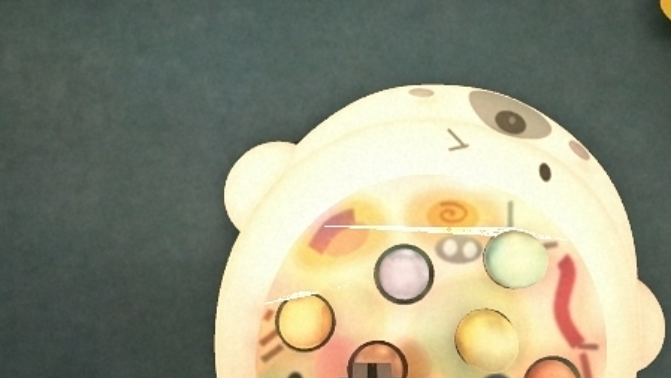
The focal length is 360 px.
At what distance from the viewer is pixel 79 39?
0.217m

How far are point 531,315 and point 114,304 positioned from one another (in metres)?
0.212

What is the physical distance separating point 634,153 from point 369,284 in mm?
167

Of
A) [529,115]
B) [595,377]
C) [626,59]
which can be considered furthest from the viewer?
[626,59]

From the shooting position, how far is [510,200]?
0.140 meters

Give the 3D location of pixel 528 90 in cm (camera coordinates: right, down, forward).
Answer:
(10.8, -5.4, 19.0)

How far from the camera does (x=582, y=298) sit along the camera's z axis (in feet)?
0.440

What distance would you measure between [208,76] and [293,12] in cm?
5.9

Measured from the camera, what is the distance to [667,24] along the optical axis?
0.606 ft

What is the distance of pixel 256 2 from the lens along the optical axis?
0.684 ft

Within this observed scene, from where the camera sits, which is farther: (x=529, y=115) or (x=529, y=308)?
(x=529, y=115)

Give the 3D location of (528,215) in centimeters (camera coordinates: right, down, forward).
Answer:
(8.0, 1.1, 13.9)

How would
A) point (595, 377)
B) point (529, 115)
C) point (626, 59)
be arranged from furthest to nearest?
point (626, 59) → point (529, 115) → point (595, 377)

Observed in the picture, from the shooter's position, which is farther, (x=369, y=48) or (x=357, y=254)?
(x=369, y=48)

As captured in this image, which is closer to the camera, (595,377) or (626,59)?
(595,377)

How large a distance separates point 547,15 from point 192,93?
0.662ft

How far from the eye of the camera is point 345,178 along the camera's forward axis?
147 millimetres

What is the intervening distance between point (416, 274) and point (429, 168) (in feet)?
0.142

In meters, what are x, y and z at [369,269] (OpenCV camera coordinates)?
(0.015, 0.034, 0.144)

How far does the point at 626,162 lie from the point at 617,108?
0.030 meters

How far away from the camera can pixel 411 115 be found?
16.1cm

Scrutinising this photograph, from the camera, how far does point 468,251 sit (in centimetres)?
14.0

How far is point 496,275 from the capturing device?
13.2 cm
